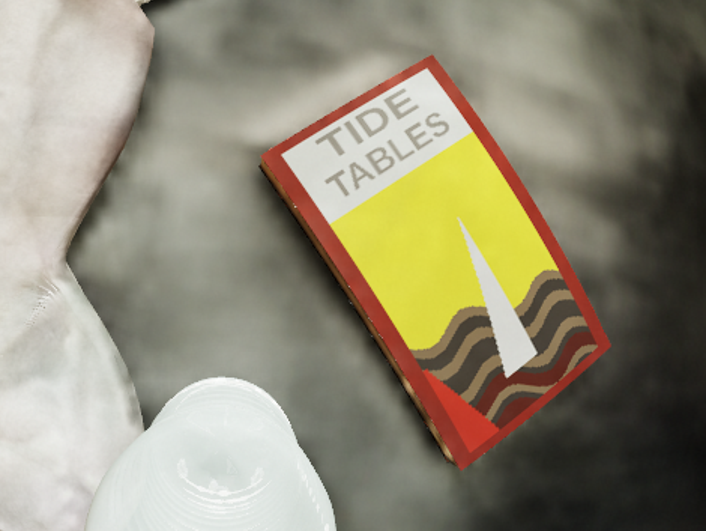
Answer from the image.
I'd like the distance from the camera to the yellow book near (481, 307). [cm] 27.0 centimetres
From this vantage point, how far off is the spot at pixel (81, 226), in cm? 25.1 centimetres
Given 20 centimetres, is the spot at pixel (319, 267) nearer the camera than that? no
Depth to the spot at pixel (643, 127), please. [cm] 33.1 centimetres
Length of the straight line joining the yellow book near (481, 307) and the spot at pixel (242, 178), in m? 0.132 metres
